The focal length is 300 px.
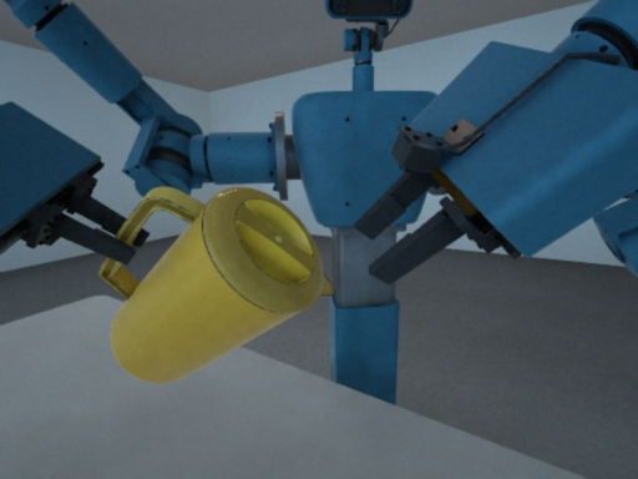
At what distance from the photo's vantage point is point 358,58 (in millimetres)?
577

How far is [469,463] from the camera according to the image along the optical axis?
38.6cm

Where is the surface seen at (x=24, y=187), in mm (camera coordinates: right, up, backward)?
(-251, 44, -253)

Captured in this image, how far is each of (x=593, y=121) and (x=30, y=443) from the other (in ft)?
2.34

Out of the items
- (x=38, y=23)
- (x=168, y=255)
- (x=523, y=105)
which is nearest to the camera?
(x=523, y=105)

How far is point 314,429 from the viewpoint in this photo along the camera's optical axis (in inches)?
17.42

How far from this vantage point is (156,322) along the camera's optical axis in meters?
0.31

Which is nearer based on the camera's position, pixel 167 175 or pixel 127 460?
pixel 127 460

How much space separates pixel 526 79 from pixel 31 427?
29.27 inches

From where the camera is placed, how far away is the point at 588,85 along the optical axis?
0.465 ft

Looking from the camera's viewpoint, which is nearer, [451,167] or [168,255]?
[451,167]

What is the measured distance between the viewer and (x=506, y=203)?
0.15 m

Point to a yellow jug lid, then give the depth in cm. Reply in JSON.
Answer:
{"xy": [279, 283], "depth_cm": 26.9}

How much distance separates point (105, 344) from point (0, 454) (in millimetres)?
275

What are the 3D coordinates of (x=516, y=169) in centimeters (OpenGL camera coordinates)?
(10.1, 3.6, -15.1)

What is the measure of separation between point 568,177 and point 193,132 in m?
0.64

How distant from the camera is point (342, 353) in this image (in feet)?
2.12

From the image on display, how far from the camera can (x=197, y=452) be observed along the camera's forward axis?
1.351 ft
